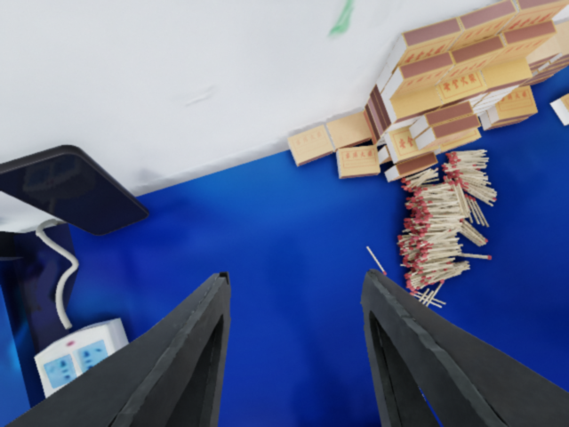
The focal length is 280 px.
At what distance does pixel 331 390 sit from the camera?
1.117 ft

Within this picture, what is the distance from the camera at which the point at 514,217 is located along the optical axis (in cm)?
36.3

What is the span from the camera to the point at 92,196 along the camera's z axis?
0.282m

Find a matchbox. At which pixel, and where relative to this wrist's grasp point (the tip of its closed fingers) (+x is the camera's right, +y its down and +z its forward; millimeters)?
(398,170), offset (131, -76, 232)

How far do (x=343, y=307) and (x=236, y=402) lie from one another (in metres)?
0.173

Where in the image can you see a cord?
(60, 290)

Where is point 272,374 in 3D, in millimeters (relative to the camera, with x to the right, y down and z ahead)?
(-15, 196, 342)

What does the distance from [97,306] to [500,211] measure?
527mm

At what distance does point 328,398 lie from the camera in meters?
0.340

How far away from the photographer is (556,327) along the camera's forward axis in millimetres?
349

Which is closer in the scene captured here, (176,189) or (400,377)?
(400,377)

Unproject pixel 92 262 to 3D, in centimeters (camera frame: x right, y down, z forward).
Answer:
(-24.4, 6.2, 35.5)

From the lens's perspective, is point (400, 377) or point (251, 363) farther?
point (251, 363)

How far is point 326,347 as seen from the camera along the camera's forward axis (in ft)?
1.134

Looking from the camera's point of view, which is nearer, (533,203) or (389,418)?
(389,418)

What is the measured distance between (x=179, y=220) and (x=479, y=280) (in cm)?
38.9

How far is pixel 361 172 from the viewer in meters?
0.353

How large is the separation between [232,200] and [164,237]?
99 millimetres

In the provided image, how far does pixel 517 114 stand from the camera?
13.65 inches
